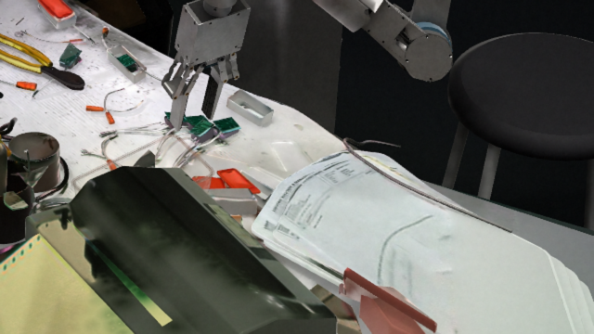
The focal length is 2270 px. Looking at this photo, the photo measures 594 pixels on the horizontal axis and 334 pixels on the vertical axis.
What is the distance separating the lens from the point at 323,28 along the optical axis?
3.433 m

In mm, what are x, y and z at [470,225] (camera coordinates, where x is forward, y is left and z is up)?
(2997, -228, -78)

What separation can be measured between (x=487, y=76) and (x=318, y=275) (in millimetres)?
1012

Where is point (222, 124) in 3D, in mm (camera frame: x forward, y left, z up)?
(3193, 105, 59)

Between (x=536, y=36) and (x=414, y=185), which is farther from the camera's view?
(x=536, y=36)

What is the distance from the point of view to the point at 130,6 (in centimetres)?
419.7

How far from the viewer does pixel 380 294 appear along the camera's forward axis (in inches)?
110.25

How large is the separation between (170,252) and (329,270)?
25.0cm

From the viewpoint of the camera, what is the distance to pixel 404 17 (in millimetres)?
2918

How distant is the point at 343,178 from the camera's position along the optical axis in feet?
10.074

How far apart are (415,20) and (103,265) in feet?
1.781

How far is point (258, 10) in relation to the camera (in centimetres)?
338.7

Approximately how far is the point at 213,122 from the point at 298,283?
1.583 feet

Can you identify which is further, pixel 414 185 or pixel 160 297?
pixel 414 185

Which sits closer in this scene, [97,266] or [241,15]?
[97,266]

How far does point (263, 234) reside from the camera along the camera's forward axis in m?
2.974

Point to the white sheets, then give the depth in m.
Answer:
[273,215], 3.009 m

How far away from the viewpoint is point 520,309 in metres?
2.862

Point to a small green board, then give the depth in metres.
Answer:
(64, 60), 3.307 metres

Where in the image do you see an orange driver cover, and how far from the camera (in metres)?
(228,178), 3.080 metres

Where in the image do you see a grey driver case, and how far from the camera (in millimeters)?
[122,69], 3305 millimeters
